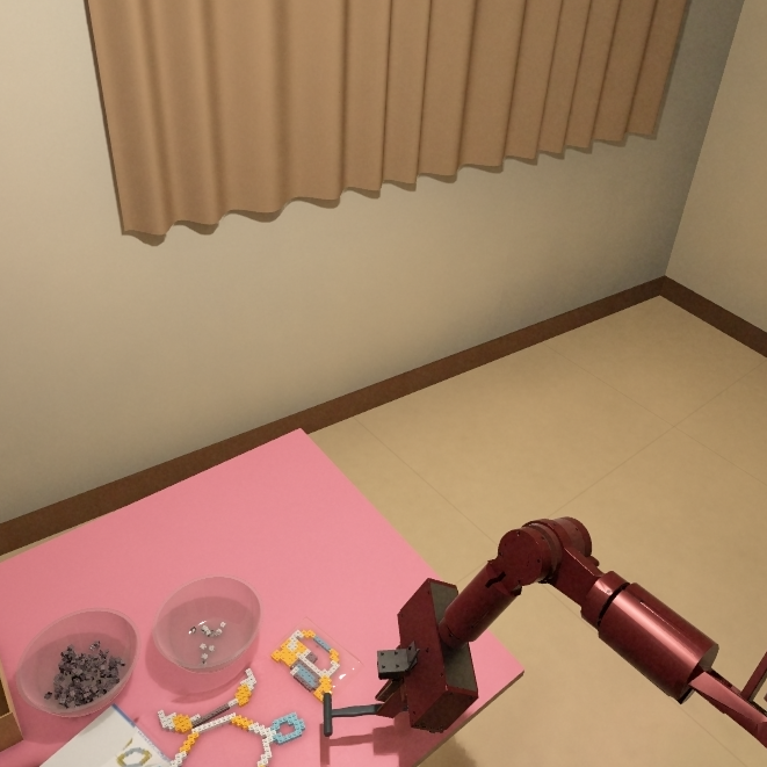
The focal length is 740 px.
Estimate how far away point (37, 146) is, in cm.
139.8
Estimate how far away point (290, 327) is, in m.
1.994
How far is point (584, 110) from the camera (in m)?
2.193
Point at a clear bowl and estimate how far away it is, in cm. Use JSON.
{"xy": [204, 593], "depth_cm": 103.5}
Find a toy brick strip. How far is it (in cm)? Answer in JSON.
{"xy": [244, 687], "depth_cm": 95.8}
